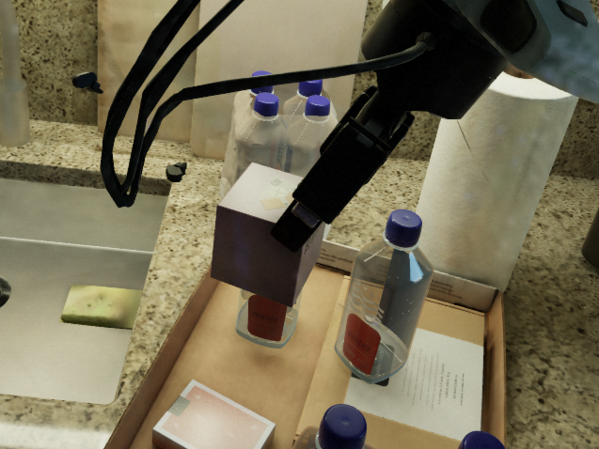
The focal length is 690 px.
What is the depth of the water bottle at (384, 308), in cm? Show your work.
True size ≈ 7.2 cm
Edge pixels: (345, 298), (419, 318)
Size in pixels = √((419 − 345)² + (318 − 298)²) = 77 px
Depth = focal length × true size ÷ size in pixels = 690 × 7.2 ÷ 77 = 64.5 cm
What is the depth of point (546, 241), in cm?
95.6
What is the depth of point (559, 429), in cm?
69.0
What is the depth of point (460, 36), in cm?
35.7
